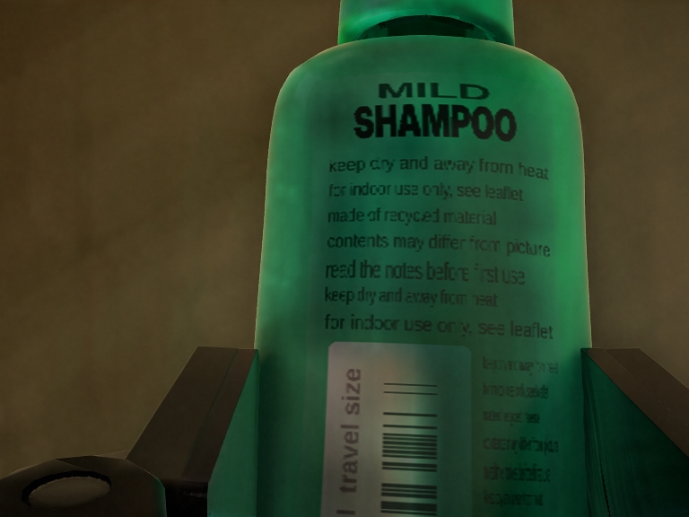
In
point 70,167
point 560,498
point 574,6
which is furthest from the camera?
point 70,167

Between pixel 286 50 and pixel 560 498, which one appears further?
pixel 286 50

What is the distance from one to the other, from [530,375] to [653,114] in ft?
0.243

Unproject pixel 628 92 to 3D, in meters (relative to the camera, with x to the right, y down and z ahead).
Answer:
(0.051, -0.030, 0.145)

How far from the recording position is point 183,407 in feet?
0.240

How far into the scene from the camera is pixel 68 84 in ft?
0.598

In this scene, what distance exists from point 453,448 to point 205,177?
3.77 inches

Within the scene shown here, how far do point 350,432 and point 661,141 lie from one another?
0.086 meters

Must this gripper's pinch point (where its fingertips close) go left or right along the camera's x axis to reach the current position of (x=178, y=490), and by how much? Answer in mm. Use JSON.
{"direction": "left", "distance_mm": 20}

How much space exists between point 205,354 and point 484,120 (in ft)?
0.136

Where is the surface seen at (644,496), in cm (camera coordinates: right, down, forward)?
(2.7, 2.1, 7.2)

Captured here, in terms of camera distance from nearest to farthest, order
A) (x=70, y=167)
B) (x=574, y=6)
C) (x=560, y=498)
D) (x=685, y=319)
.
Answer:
(x=560, y=498)
(x=685, y=319)
(x=574, y=6)
(x=70, y=167)

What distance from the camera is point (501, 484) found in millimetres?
86

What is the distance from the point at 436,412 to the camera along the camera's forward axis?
87 mm

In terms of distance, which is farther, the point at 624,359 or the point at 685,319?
the point at 685,319

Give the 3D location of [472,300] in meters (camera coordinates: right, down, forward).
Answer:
(0.014, 0.005, 0.090)

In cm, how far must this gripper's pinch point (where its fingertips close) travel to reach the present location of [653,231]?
6.4

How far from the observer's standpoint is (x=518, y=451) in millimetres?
87

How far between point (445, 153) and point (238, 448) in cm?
4.1

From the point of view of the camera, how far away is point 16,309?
16.9 cm

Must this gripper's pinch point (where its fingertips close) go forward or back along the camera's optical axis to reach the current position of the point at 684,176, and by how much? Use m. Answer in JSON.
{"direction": "forward", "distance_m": 0.041}

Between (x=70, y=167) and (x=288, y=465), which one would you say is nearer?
(x=288, y=465)

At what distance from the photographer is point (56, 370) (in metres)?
0.163

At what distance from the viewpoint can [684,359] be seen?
0.428 ft

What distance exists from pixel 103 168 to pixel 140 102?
16 mm

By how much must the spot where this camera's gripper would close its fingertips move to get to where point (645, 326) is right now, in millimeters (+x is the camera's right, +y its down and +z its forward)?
(41, -9, 36)

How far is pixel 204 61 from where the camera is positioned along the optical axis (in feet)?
0.570
